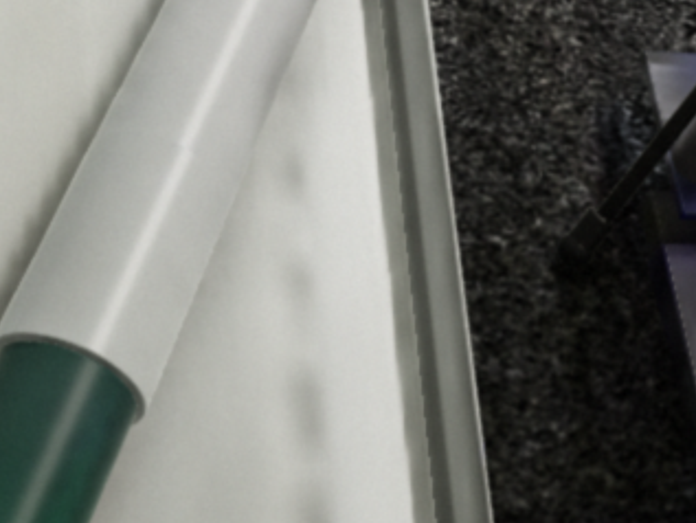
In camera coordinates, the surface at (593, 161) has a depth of 1.111 metres.
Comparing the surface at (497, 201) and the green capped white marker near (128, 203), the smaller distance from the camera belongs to the green capped white marker near (128, 203).
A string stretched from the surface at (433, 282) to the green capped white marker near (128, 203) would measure 0.043 metres.
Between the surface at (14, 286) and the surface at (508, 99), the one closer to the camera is the surface at (14, 286).
